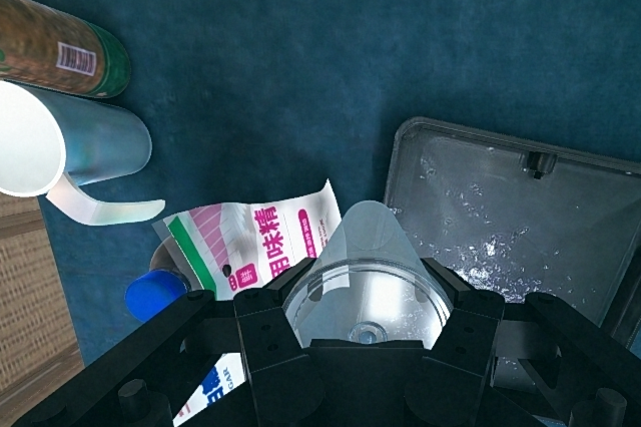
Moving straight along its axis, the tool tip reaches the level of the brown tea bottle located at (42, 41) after 3.4 inches.
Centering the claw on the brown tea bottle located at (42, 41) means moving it 8.9 inches to the left and 5.1 inches up.
